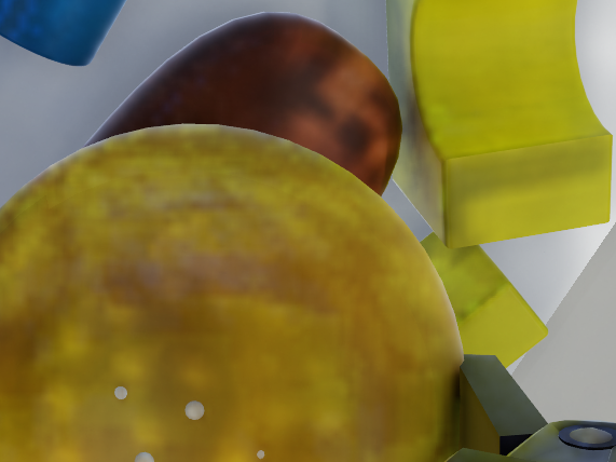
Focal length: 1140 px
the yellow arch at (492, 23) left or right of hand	right
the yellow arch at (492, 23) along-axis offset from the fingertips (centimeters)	3.2
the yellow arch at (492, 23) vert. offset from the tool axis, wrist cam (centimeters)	up: 5.5
